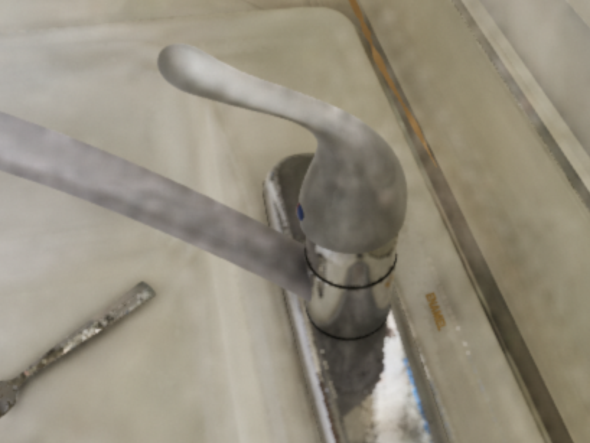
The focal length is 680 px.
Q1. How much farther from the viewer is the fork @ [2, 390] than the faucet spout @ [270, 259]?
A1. 23.7cm

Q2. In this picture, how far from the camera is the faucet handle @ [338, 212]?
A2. 28.4cm

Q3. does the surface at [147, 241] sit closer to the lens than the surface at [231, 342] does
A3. nope

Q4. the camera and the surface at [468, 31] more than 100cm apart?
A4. nope

